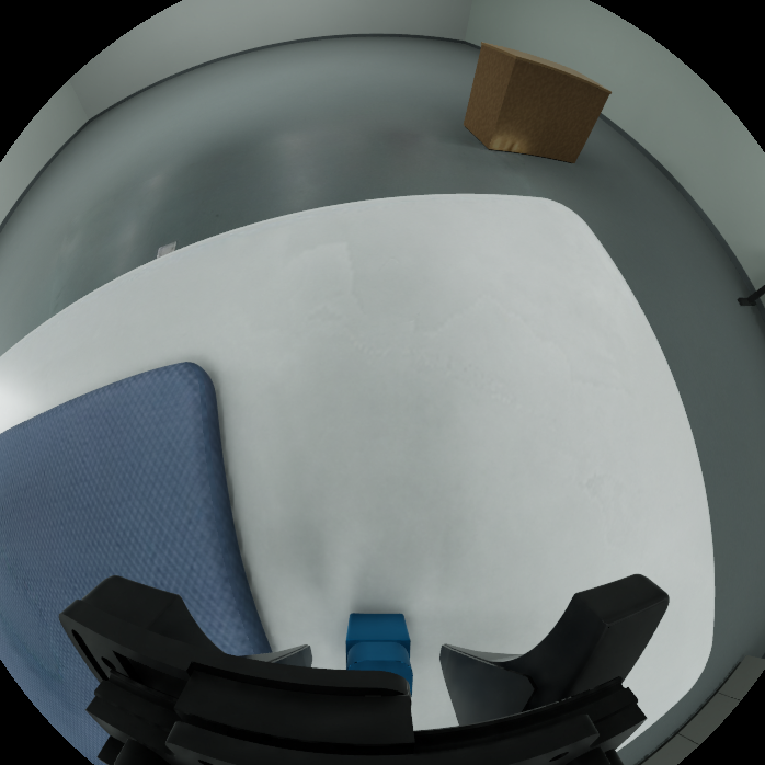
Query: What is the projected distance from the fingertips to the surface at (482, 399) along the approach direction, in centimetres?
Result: about 9.3 cm
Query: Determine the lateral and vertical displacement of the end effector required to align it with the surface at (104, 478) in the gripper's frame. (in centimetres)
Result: left: 18.4 cm, up: 6.8 cm
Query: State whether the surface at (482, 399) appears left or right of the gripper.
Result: right
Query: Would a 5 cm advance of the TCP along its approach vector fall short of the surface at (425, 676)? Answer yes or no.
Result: no
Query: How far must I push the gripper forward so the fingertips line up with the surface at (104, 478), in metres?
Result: about 0.044 m
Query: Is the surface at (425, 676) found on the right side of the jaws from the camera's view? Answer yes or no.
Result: yes
